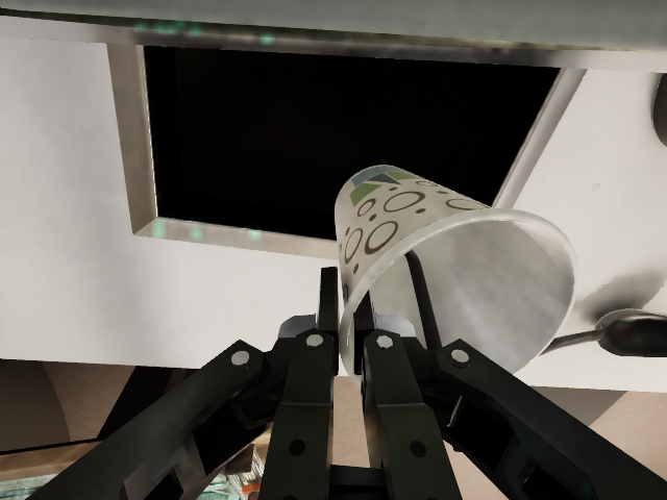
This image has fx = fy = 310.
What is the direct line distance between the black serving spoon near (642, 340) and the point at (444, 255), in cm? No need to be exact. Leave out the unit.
32
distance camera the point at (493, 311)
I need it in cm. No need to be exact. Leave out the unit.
14
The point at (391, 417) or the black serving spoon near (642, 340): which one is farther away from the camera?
black serving spoon near (642, 340)
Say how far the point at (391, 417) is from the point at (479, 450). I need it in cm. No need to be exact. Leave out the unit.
4
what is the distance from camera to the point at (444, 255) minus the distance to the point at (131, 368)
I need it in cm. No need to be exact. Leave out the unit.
-134
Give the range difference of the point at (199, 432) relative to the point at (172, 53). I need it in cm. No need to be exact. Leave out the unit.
-13
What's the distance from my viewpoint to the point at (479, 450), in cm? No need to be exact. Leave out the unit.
8
